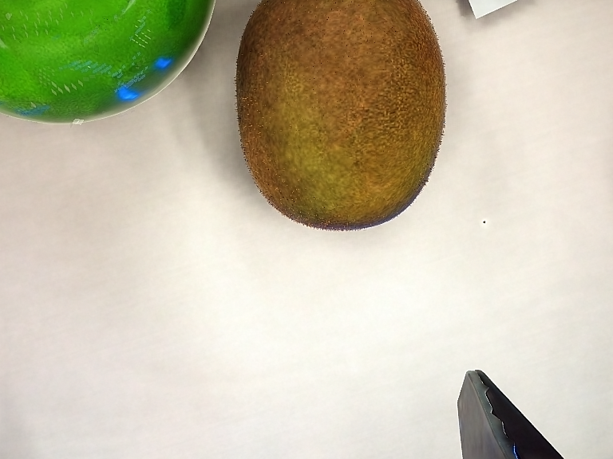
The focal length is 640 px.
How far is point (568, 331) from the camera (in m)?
0.23
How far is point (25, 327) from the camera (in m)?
0.21
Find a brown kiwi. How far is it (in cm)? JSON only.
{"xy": [334, 158], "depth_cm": 16.0}
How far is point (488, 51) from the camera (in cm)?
21.1
